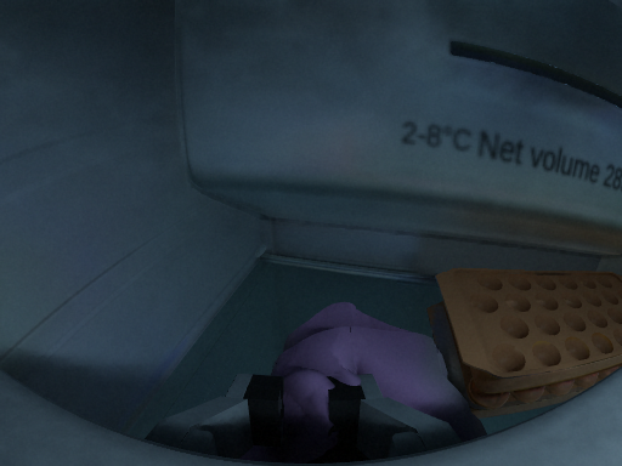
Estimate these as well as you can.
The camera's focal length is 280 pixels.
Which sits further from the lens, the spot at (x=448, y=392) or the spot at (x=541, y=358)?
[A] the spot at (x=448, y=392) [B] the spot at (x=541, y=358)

B

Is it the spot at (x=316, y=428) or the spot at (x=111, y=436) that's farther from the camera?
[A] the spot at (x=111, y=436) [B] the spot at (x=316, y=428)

B

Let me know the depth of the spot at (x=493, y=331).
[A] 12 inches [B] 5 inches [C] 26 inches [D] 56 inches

B

